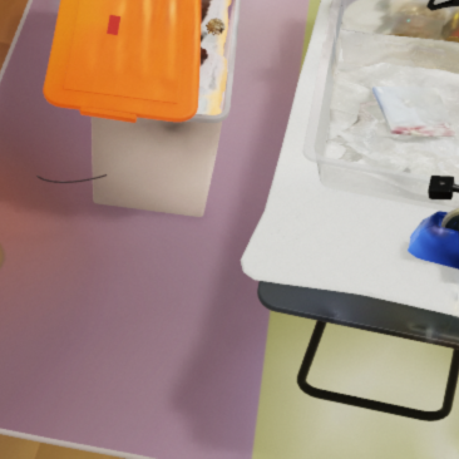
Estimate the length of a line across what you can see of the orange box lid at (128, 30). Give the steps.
Real span ≈ 31.6 cm
Edge pixels: (56, 19), (200, 42)
Span in the image = sqrt((200 - 56)^2 + (42 - 19)^2) = 146 px
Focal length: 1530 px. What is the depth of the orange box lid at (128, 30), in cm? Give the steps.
Distance = focal length * real span / span in the image = 1530 * 31.6 / 146 = 331.2 cm
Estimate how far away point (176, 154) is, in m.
3.263
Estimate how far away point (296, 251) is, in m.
2.841
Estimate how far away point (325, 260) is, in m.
2.830
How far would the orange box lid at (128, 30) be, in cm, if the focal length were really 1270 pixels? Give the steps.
Distance = focal length * real span / span in the image = 1270 * 31.6 / 146 = 274.9 cm
